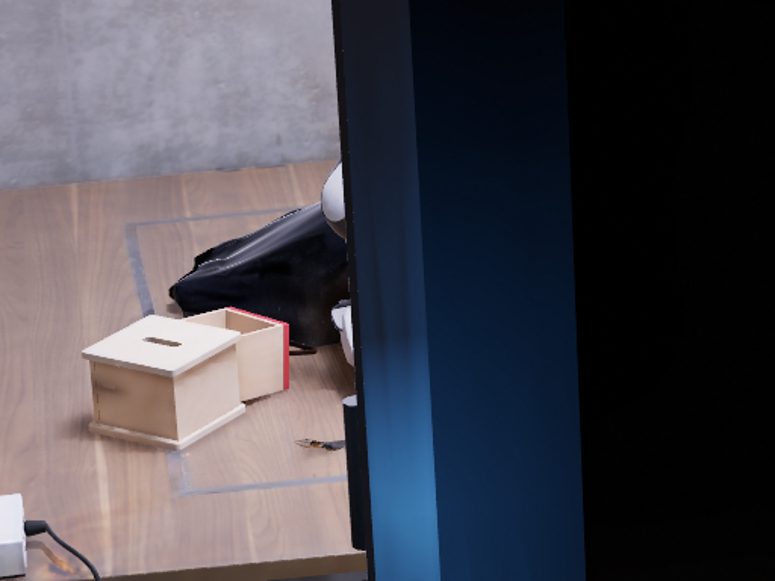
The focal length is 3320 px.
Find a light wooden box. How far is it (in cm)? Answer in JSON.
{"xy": [149, 374], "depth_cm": 417.8}
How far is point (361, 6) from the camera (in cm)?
239.4
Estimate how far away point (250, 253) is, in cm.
456.6
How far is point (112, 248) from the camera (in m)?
4.928
